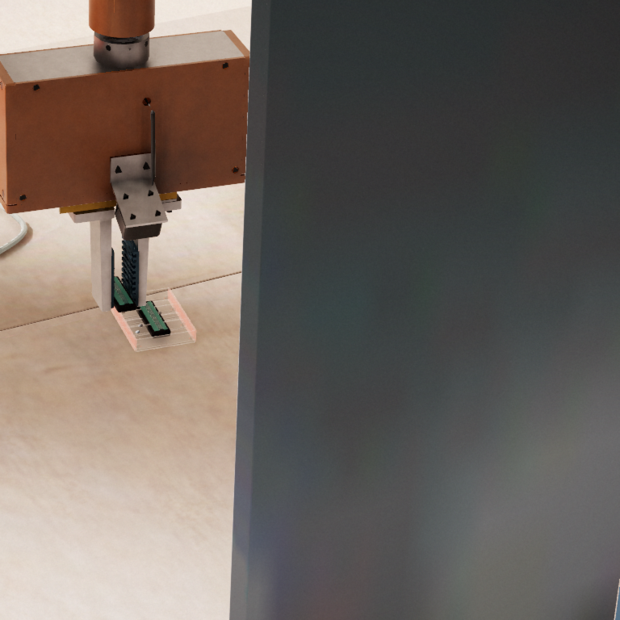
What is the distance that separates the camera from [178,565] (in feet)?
4.66

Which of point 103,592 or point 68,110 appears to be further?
point 68,110

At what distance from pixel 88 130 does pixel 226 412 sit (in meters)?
0.19

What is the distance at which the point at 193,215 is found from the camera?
5.802ft

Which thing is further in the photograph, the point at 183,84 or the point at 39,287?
the point at 39,287

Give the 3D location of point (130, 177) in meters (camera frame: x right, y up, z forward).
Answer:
(-0.111, 0.082, 1.551)

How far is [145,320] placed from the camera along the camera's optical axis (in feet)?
5.34

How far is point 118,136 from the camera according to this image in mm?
1536

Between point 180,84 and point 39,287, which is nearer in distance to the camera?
point 180,84

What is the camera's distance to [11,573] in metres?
1.41

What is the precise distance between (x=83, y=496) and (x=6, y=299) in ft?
0.76

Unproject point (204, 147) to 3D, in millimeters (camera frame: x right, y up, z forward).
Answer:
(-65, 101, 1562)

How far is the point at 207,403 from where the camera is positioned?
5.125 feet

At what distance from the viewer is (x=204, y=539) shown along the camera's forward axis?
4.727 feet

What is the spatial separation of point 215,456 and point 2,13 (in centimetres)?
65.2

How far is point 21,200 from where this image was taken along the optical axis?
1533mm

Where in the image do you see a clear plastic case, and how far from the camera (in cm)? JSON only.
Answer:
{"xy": [127, 325], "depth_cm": 161.7}

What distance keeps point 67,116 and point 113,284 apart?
5.21 inches
